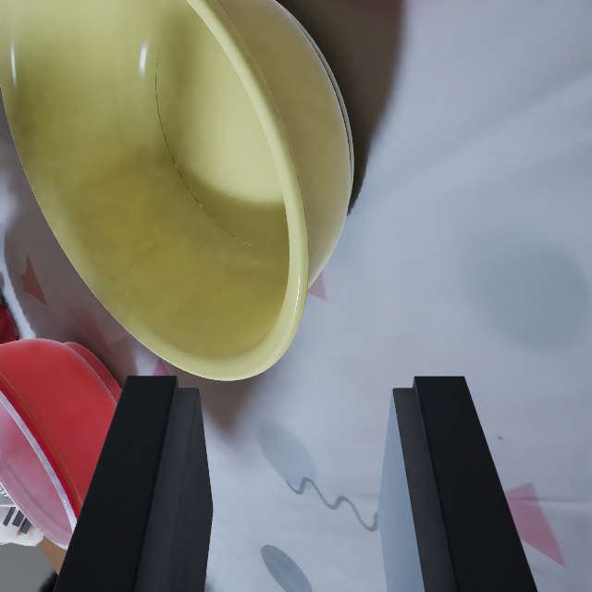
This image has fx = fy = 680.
Query: how far the spot at (589, 350) from the spot at (22, 399)
I need it in inches.
Result: 9.7in
Query: Distance of the spot at (538, 267) relative to the spot at (74, 228)? I need it in inches.
Result: 5.5in
Query: How far away from the viewer does the spot at (552, 460) sit? I need it in inches.
Result: 6.8in
Query: Can you tell if the spot at (22, 399) is closer to the camera than the spot at (417, 426)? Yes or no?
Result: no
Query: Is the gap between the camera and the spot at (467, 520) smaller than 7in? Yes or no?
Result: yes
Query: how far away is the spot at (538, 267) from the camera in this shot
I need it in inches.
Result: 5.9in
Query: Compute the norm of the vector from the spot at (467, 520) to the spot at (552, 460). I need it in inches.
Result: 4.4in
